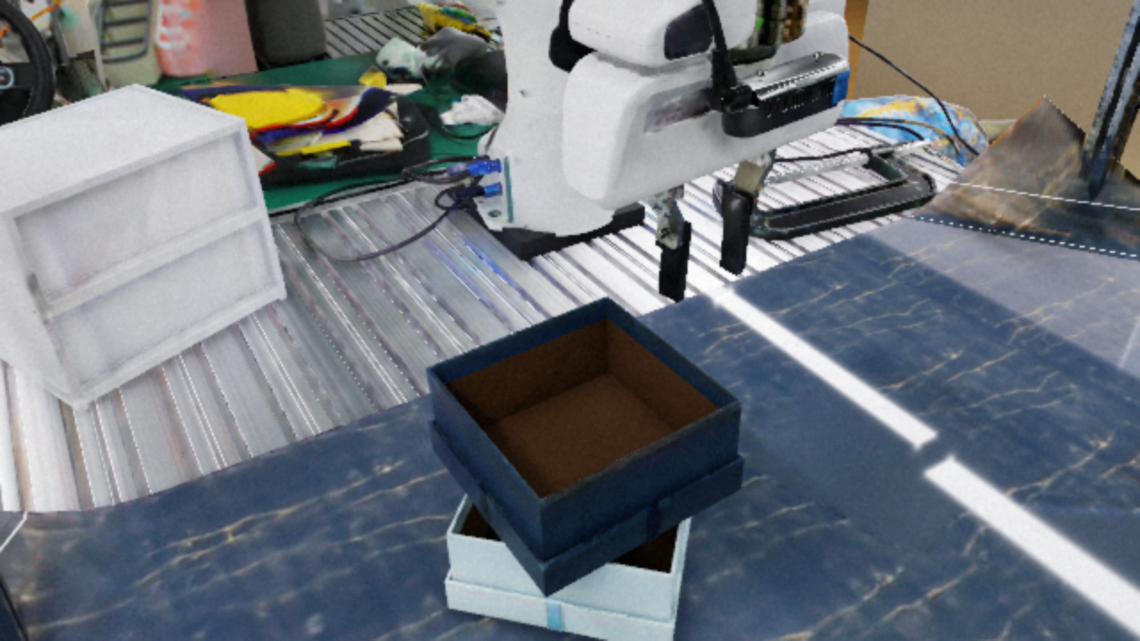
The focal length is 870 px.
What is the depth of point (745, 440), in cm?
73.6
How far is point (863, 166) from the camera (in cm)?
118.8
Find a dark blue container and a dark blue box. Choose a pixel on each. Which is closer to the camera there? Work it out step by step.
Dark blue container: pixel (622, 536), depth ≈ 52.2 cm
Dark blue box: pixel (554, 437), depth ≈ 61.2 cm
Comparison: 52.2 < 61.2
Closer: dark blue container
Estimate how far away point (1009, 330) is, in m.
0.866
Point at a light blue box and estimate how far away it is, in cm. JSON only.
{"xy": [656, 631], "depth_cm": 55.5}
